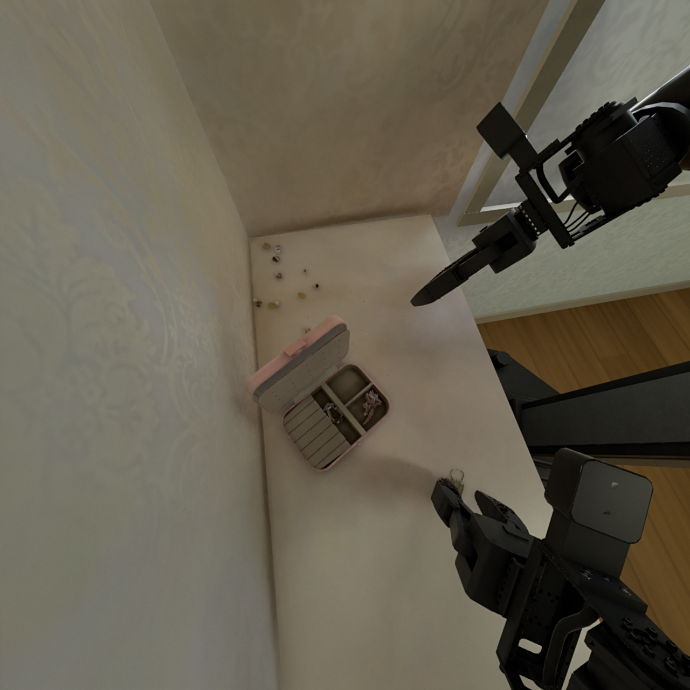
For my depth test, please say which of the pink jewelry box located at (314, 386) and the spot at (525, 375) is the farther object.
the spot at (525, 375)

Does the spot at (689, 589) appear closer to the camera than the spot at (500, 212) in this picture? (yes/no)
no

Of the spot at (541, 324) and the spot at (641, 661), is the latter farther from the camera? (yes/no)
no

